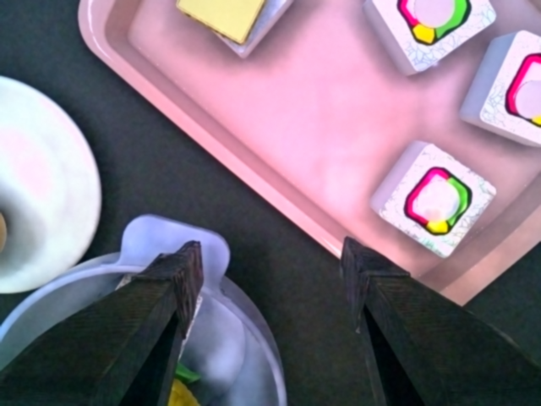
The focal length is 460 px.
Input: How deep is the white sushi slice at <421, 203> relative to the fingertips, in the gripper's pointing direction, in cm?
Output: about 4cm
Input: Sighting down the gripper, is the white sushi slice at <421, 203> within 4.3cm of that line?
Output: no
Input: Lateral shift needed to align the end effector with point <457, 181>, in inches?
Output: right 3in
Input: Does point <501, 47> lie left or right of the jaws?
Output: right
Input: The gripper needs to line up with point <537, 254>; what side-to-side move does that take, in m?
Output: right 0.13m
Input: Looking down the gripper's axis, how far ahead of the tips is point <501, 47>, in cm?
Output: about 7cm
